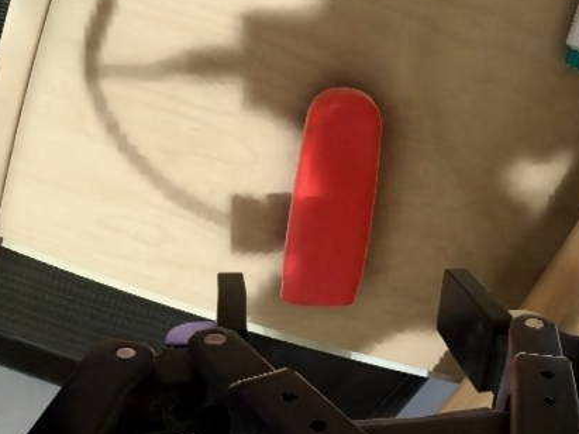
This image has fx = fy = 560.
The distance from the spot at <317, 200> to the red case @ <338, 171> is 0.018 meters.
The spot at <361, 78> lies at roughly 0.251 meters from the camera.
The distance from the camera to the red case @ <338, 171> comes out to 0.254 meters.
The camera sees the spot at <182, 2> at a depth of 0.226 meters.
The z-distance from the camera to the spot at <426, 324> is 0.337 meters.
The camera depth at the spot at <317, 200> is 0.261 meters.
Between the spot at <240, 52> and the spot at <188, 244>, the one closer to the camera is the spot at <240, 52>.
